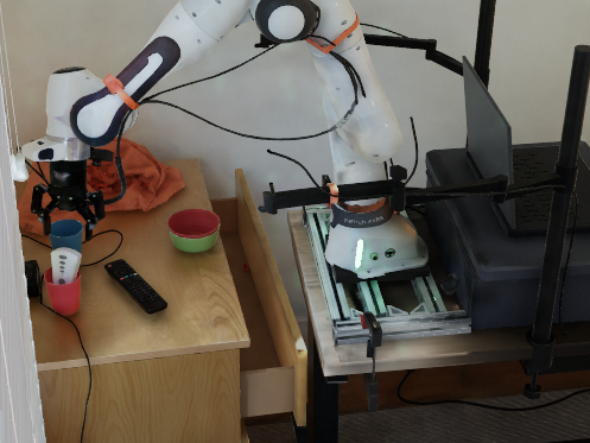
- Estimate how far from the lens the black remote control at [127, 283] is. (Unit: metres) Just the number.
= 2.46
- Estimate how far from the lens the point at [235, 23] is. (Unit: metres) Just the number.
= 2.18
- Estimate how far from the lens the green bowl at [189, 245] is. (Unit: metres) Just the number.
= 2.59
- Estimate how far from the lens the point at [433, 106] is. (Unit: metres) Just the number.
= 3.15
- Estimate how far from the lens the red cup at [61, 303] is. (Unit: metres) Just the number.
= 2.37
